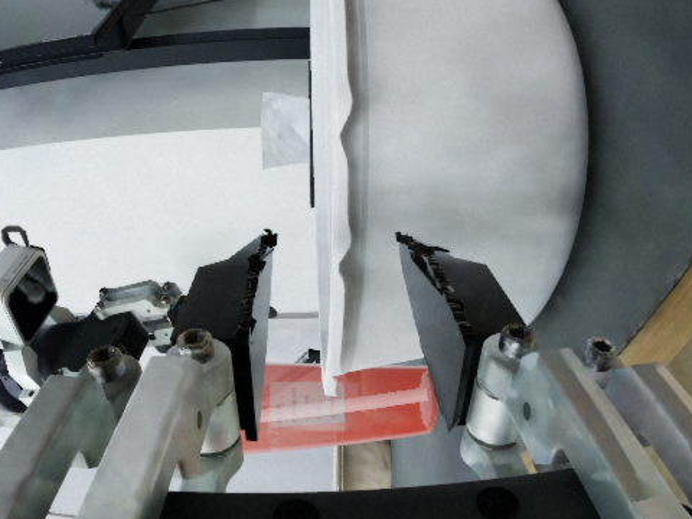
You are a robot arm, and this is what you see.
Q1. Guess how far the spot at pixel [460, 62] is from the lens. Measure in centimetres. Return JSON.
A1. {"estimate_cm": 14.6}

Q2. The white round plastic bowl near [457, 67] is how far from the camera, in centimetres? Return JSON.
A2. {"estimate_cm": 14.6}

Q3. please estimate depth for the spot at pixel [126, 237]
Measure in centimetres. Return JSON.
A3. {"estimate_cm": 103.1}

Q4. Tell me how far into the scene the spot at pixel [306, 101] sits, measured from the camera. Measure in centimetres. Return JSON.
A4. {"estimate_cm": 71.2}

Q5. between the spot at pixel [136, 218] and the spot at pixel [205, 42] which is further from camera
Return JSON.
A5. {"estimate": "spot at pixel [136, 218]"}

